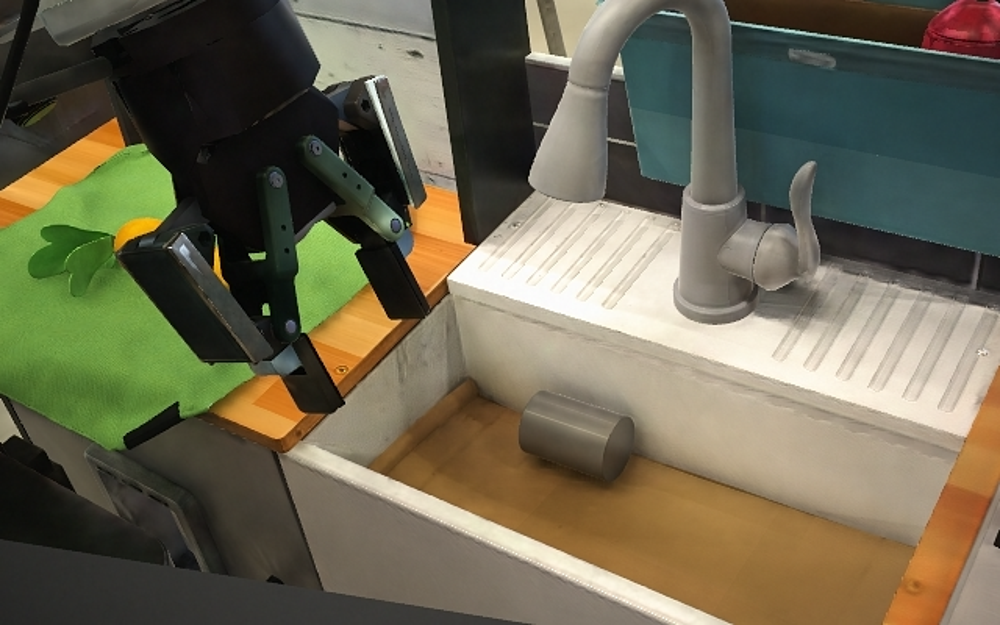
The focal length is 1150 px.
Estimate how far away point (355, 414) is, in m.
0.69
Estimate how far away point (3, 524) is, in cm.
42.3
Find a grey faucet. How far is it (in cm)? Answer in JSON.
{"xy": [578, 157], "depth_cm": 54.8}
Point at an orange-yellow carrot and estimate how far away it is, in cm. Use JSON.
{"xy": [58, 255], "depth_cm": 78.9}
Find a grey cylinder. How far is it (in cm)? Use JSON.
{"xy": [589, 428], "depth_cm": 70.2}
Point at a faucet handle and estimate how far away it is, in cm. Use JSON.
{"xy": [775, 257], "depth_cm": 62.5}
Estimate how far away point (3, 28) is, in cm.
44.6
